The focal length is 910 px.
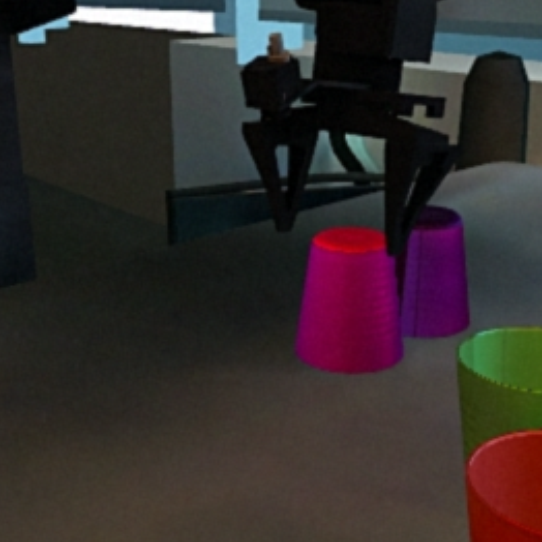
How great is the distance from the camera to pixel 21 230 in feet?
3.075

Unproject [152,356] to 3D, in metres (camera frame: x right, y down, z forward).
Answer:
(-0.082, 0.060, 0.627)

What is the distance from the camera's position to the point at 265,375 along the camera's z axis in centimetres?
59.9

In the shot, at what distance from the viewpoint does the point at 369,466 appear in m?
0.490

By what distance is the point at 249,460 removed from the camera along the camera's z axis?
496mm

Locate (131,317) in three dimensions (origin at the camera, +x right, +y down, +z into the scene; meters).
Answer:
(-0.107, 0.036, 0.697)

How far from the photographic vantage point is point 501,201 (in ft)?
3.369

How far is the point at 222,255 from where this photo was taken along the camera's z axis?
84.4 centimetres

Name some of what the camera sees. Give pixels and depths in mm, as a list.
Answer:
- magenta plastic cup (344, 307): 591 mm

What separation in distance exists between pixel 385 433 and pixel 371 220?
0.458 m

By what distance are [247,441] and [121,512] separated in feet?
0.305

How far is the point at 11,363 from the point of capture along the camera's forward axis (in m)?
0.618

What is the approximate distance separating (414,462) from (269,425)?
89mm

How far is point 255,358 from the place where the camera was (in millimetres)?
624
